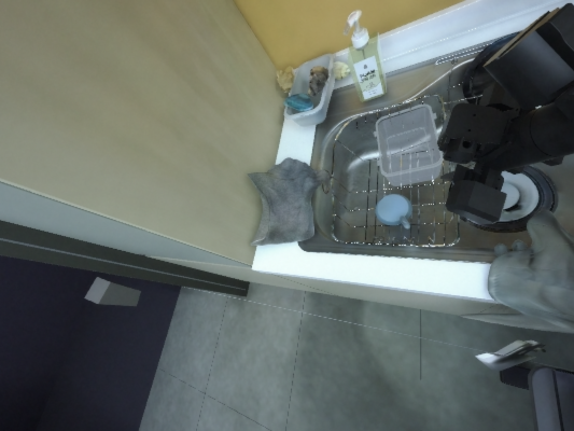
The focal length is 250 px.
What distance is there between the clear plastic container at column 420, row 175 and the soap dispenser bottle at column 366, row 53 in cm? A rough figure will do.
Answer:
29 centimetres.
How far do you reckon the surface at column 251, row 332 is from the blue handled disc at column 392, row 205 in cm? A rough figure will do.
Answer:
129 centimetres.
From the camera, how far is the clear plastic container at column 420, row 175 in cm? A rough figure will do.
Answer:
57 centimetres.
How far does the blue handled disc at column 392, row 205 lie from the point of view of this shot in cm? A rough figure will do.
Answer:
61 centimetres.
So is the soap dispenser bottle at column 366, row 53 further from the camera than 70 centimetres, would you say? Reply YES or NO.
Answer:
NO.
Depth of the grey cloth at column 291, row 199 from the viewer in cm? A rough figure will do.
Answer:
65 centimetres.
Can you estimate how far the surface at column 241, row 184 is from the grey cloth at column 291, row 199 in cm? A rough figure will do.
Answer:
13 centimetres.
